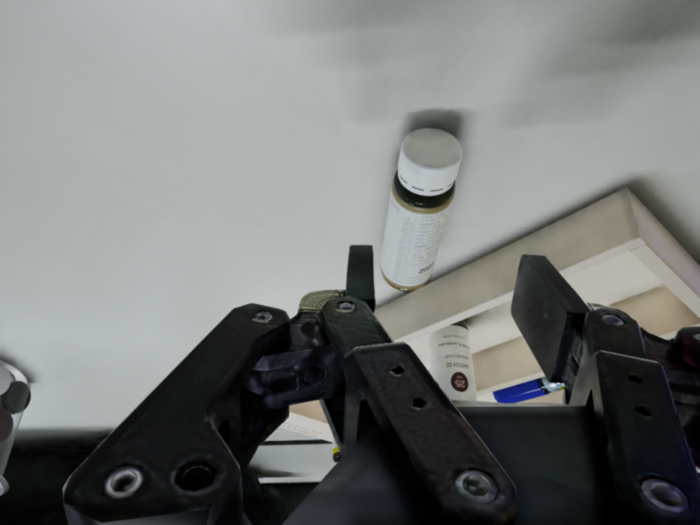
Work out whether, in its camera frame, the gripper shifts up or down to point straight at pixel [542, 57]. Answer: up
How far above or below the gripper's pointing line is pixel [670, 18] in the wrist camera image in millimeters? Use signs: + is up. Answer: 75
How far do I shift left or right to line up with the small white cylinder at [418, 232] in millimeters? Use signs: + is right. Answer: -3
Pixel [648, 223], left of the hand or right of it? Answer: right
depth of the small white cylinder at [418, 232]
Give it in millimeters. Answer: 206
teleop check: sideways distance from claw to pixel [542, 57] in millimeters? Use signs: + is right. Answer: 32
